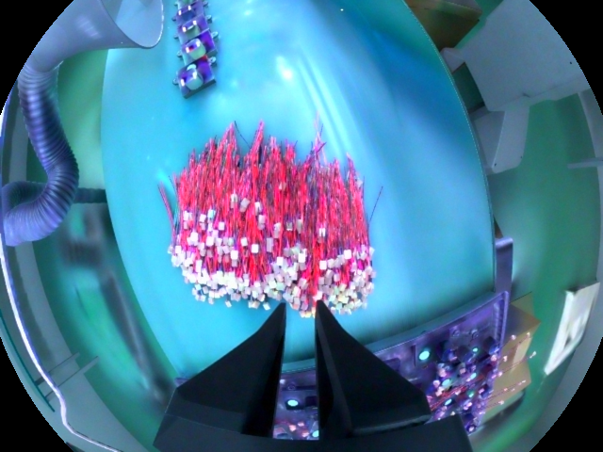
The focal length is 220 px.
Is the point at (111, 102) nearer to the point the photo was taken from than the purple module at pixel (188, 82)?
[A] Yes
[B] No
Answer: B
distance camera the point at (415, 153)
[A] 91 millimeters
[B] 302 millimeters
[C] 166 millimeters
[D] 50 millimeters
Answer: C
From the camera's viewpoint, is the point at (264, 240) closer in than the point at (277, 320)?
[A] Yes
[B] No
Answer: B
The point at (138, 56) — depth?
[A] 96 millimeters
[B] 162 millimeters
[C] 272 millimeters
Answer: B
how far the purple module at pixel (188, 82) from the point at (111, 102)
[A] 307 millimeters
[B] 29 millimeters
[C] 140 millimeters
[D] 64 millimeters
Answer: C
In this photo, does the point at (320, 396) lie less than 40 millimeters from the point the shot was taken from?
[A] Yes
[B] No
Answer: B
